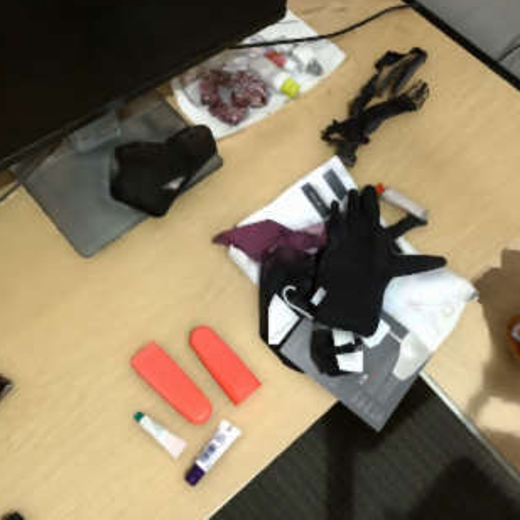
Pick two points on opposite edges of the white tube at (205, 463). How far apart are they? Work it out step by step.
True size ≈ 8.3 cm
Edge pixels: (191, 486), (232, 425)
Size in pixels = √((232 − 191)² + (486 − 425)²) = 73 px
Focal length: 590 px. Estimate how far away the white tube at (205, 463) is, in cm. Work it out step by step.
Depth = focal length × true size / size in pixels = 590 × 8.3 / 73 = 67.1 cm
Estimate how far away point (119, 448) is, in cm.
69.8
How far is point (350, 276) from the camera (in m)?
0.744
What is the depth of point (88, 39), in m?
0.597
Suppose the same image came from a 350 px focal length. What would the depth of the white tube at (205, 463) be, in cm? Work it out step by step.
Depth = focal length × true size / size in pixels = 350 × 8.3 / 73 = 39.8 cm
